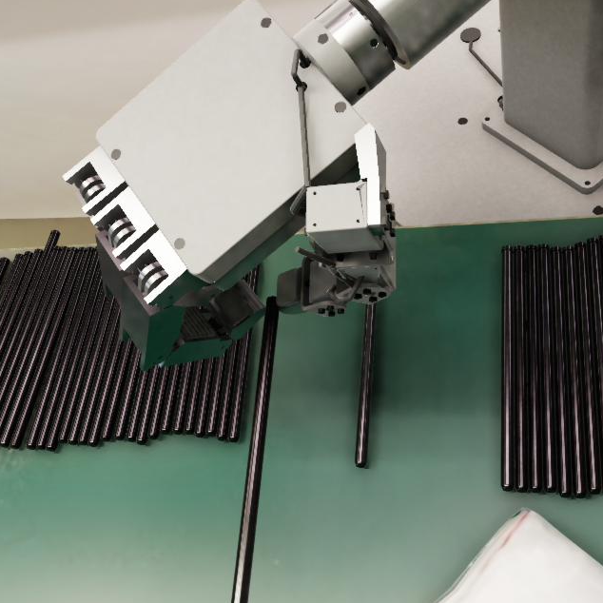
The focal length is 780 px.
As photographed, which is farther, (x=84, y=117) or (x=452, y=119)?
(x=84, y=117)

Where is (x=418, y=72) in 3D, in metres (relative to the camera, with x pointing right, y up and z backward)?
(0.161, 0.313, -1.067)

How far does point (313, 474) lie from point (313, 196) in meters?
0.227

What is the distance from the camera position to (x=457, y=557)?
447mm

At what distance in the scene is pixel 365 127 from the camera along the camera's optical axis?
12.92 inches

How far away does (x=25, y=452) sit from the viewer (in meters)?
0.557

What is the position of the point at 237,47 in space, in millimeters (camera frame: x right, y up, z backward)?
(-30, 119, -363)

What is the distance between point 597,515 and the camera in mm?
440

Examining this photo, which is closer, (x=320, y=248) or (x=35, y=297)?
(x=320, y=248)

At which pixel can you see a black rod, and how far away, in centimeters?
(248, 509), 38.0 centimeters

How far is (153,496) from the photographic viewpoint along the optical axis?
514 mm

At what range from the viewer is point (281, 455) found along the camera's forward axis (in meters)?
0.507

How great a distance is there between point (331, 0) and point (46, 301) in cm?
147.3

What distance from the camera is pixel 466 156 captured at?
38.12 inches

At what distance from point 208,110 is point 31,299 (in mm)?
328

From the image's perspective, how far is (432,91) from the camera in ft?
3.419

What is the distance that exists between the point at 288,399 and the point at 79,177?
0.218 m

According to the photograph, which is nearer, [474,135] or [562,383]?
[562,383]
